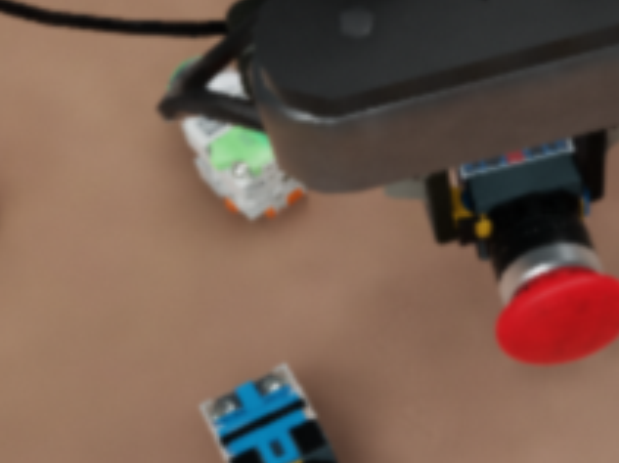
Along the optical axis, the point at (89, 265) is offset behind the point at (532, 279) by 0.10 m.
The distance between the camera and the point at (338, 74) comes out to 0.22 m.
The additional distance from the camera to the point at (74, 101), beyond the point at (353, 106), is 0.30 m.
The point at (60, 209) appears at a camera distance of 0.49 m.
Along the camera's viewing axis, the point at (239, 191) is 0.46 m out.
